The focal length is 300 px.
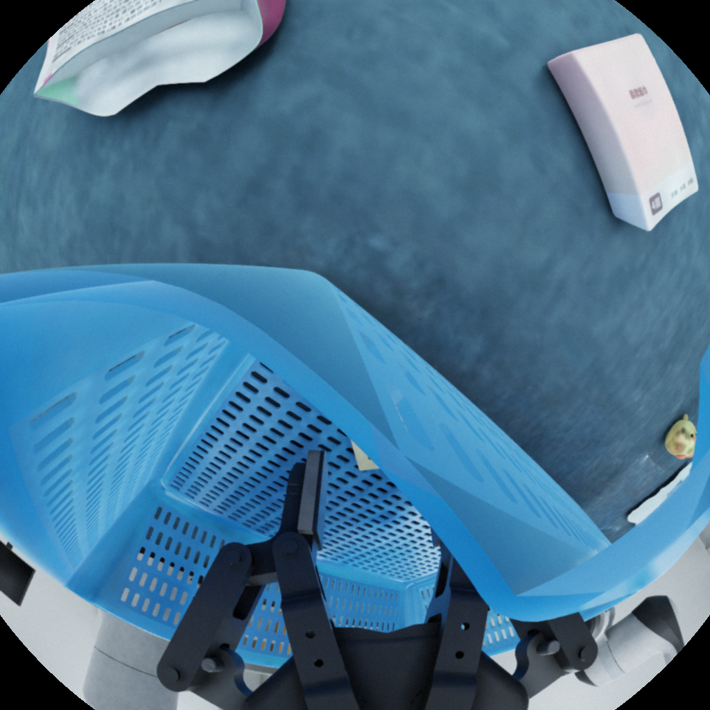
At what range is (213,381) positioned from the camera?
0.407ft

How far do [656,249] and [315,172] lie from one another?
0.168 m

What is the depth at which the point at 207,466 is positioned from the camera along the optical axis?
15.7 centimetres

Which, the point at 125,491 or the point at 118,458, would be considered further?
the point at 125,491

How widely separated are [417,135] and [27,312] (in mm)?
109

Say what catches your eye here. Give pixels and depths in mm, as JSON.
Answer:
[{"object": "yellow toy chick", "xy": [674, 444], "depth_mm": 146}, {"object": "blue basket", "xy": [128, 468], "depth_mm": 95}, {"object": "pale pink box", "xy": [618, 141], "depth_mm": 58}]

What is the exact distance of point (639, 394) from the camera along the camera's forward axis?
0.139 m

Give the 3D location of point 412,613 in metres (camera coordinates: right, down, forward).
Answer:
(0.061, 0.272, 0.233)

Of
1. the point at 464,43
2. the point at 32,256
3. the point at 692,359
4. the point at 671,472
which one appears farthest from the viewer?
the point at 671,472

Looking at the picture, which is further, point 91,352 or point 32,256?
point 32,256

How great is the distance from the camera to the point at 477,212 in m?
0.095

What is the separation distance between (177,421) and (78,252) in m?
0.099

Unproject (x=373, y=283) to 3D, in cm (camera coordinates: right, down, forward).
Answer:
(0.7, -2.6, 10.9)

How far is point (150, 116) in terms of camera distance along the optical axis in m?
0.072

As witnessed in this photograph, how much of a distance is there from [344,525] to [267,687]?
0.477ft

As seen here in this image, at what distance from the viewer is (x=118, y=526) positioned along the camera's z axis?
0.132 m

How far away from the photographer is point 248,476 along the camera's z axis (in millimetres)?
160

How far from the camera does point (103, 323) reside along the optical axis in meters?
0.029
